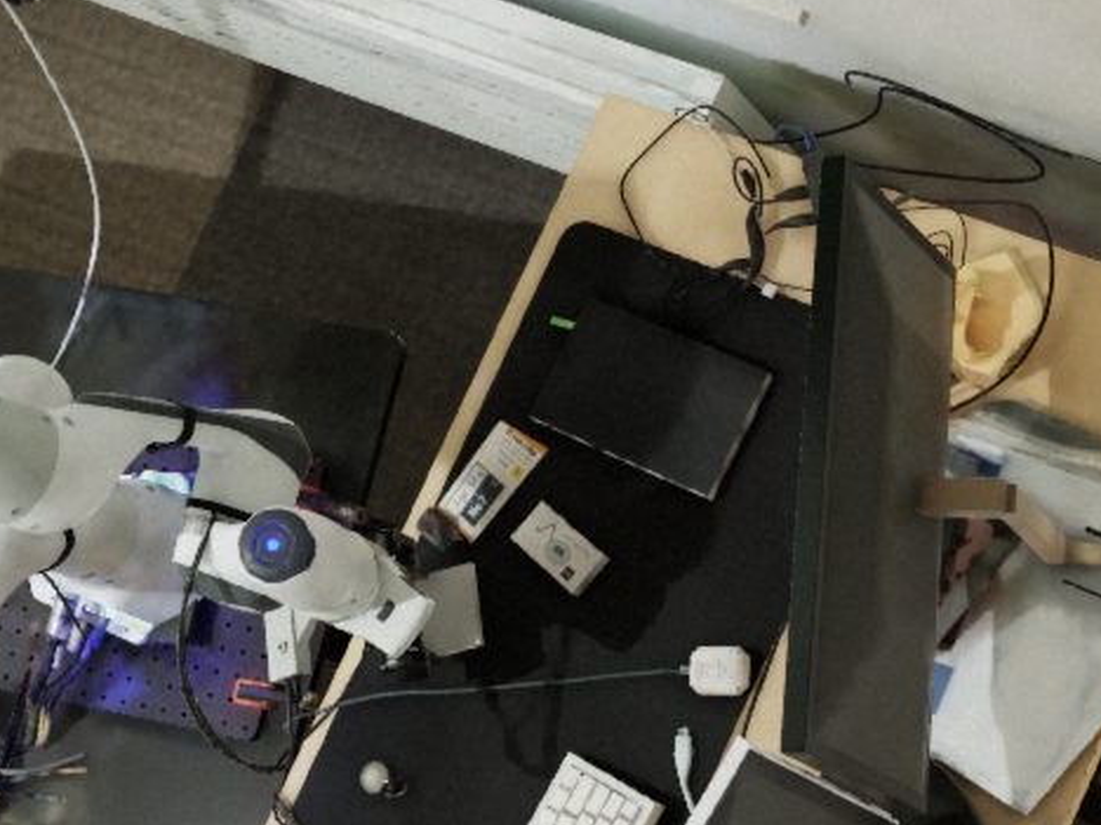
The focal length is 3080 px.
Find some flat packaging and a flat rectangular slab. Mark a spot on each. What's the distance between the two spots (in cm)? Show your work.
Flat packaging: at (490, 461), depth ≈ 315.9 cm
Flat rectangular slab: at (692, 393), depth ≈ 307.8 cm
Gap across the image ≈ 21.5 cm
Depth gap = 315.9 − 307.8 = 8.1 cm
Straight-line distance = √(gap across the image² + depth gap²) = √(21.5² + 8.1²) = 23.0 cm
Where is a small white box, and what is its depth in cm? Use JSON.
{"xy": [563, 560], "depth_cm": 308.3}
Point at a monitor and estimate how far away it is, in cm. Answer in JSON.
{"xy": [864, 412], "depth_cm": 262.0}
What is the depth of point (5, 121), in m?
4.474
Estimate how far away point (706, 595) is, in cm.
303.1
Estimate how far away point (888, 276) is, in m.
2.680
